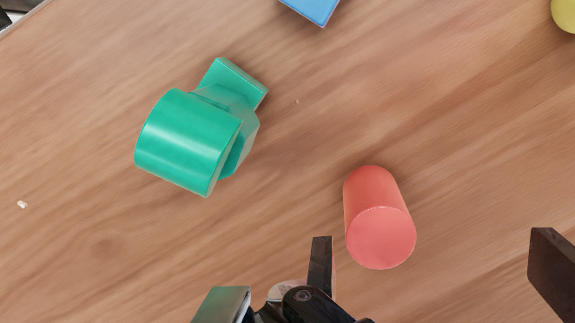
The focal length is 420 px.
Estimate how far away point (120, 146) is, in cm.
22.9
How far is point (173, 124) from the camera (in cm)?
15.2
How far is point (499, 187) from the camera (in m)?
0.23
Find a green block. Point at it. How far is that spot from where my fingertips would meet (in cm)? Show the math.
Where the fingertips would meet: at (426, 245), depth ≈ 16.4 cm
Green block: at (241, 82), depth ≈ 20.3 cm
Forward = object depth - fingertip depth = 20.3 - 16.4 = 3.9 cm
Right of the fingertips ≈ -8.0 cm
Down from the fingertips ≈ -7.2 cm
Straight-line distance = √(forward² + right² + down²) = √(3.9² + (-8.0)² + (-7.2)²) = 11.4 cm
